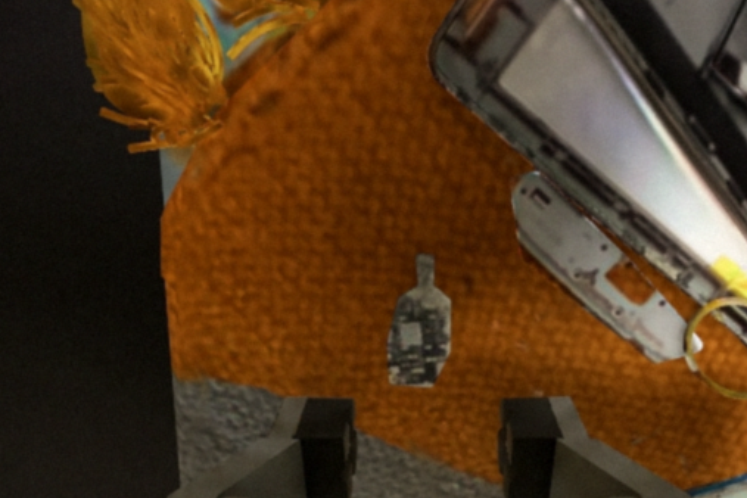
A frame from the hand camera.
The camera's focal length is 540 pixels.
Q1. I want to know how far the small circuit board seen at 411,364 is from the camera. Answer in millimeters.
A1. Roughly 146 mm

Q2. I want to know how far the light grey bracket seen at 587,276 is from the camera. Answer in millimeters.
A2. Roughly 136 mm

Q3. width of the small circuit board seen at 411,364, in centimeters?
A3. Roughly 1.5 cm

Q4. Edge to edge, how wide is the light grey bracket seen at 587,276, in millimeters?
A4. Roughly 17 mm

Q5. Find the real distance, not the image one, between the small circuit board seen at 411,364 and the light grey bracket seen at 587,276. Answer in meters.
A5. Roughly 0.050 m

